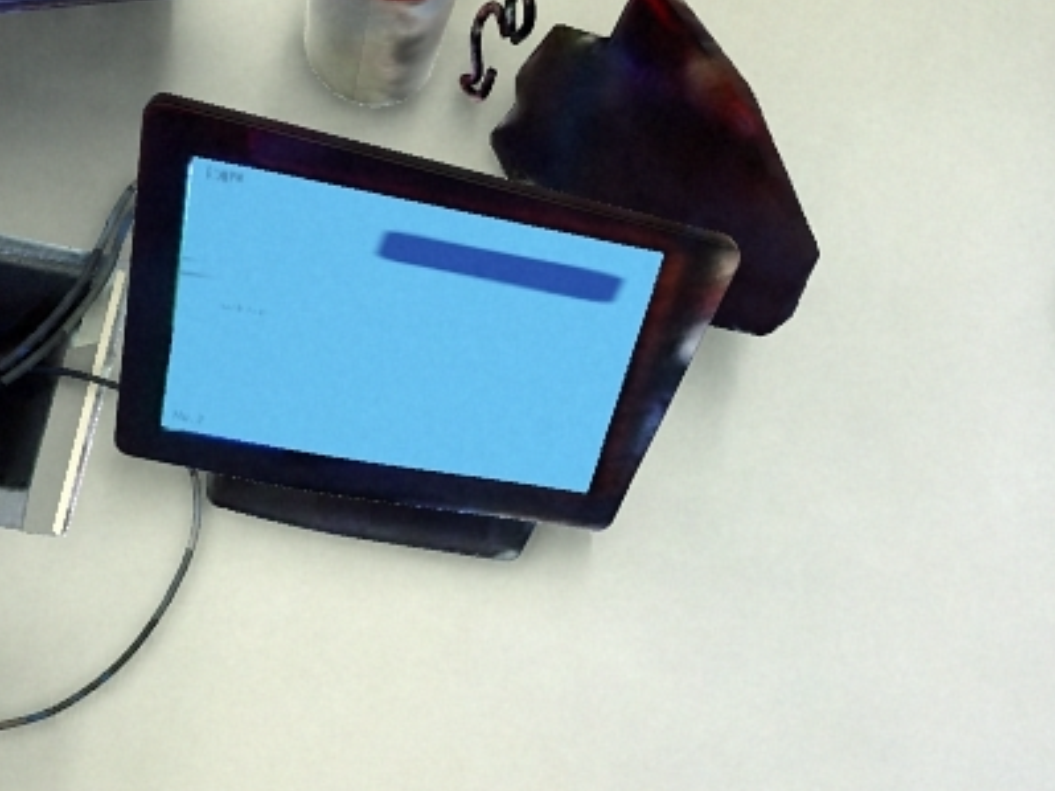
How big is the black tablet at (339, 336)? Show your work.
Real size ≈ 26.1 cm
Endpoints: (129, 284), (663, 417)
Size in the image = √((663 - 129)² + (417 - 284)²) = 550 px
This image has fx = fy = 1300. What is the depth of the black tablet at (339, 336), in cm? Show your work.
Depth = focal length · real size / size in the image = 1300 · 26.1 / 550 = 61.7 cm
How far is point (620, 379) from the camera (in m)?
0.630
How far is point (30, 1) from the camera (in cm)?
54.6
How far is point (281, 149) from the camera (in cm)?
55.6
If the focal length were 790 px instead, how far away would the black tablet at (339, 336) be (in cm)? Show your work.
Depth = focal length · real size / size in the image = 790 · 26.1 / 550 = 37.5 cm
